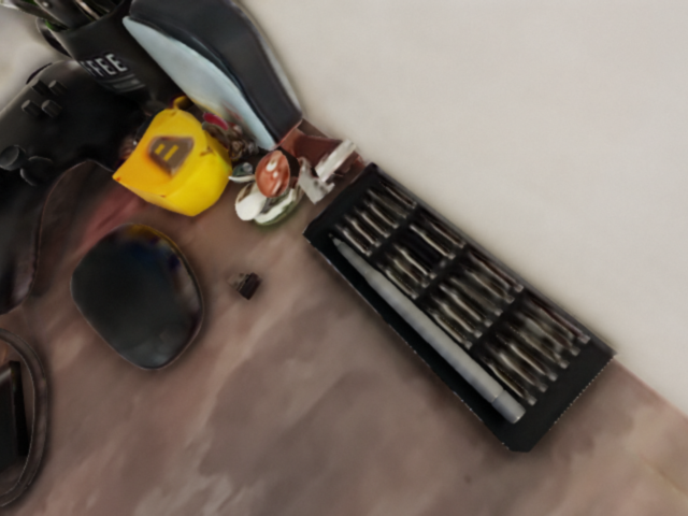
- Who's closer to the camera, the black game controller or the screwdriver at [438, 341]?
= screwdriver
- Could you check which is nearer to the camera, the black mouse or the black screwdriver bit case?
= black screwdriver bit case
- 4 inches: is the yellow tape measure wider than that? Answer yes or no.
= no
